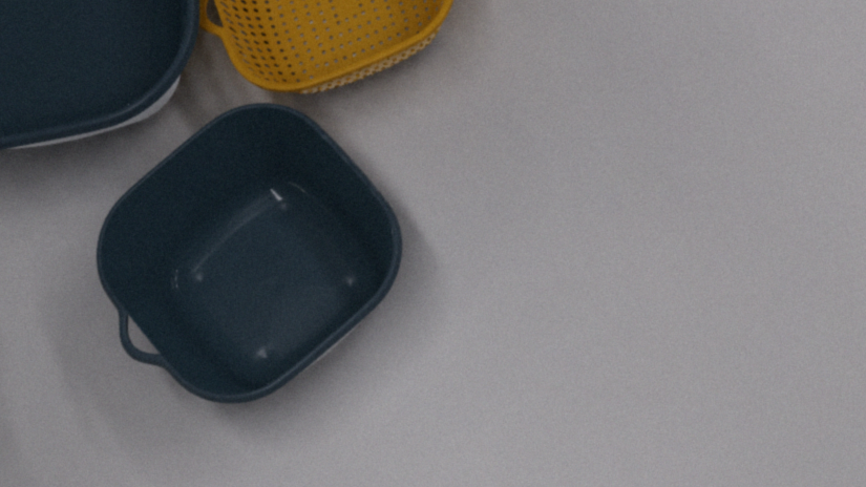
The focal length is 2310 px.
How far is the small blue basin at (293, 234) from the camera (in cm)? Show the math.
True span ≈ 16.2 cm
Opposite edges: (130, 356), (353, 161)
Apparent span = √((353 − 130)² + (356 − 161)²) = 296 px
Distance = focal length × true span / apparent span = 2310 × 16.2 / 296 = 126.4 cm
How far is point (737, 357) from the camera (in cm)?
125.9
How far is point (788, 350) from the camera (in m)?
1.255
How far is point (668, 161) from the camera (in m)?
1.305
